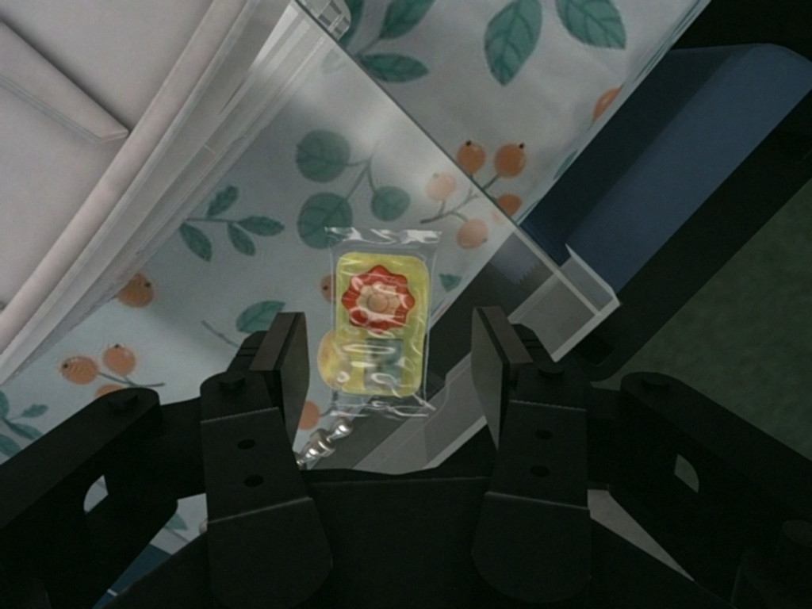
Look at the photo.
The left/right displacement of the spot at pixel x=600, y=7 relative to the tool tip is 0.11 meters to the right.
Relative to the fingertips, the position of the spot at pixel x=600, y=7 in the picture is higher.
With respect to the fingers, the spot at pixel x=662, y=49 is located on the right.
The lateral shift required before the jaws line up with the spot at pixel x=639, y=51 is 0.14 meters to the right.
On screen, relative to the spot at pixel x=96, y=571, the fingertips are higher.
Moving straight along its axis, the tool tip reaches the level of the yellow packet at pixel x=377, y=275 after 0.04 meters.
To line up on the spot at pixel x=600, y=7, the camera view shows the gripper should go up.
